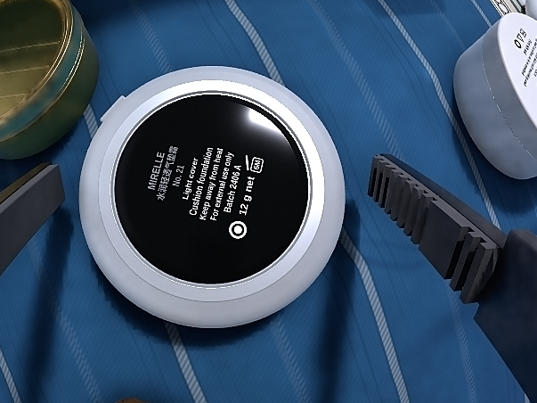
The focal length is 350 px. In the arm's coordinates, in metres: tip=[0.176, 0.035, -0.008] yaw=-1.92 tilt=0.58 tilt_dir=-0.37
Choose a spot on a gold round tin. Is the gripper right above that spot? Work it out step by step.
Gold round tin: at (26, 142)
Spot straight below the gripper: (216, 177)
Offset right in the image ~ -0.066 m
Offset up in the image ~ 0.017 m
Image right, in the arm's axes = (cos(yaw), sin(yaw)) = (cos(-1.92), sin(-1.92)) = (-0.342, -0.940)
Image up, in the arm's axes = (-sin(yaw), cos(yaw)) = (0.940, -0.342)
Move = offset right * image right + offset up * image up = -0.066 * (-0.342, -0.940) + 0.017 * (0.940, -0.342) = (0.039, 0.056) m
Goal = tip + move = (0.176, 0.035) + (0.039, 0.056) = (0.215, 0.091) m
Length of the move = sqrt(0.039**2 + 0.056**2) = 0.068 m
Lined up (within 0.02 m)? 0.068 >= 0.02, so no
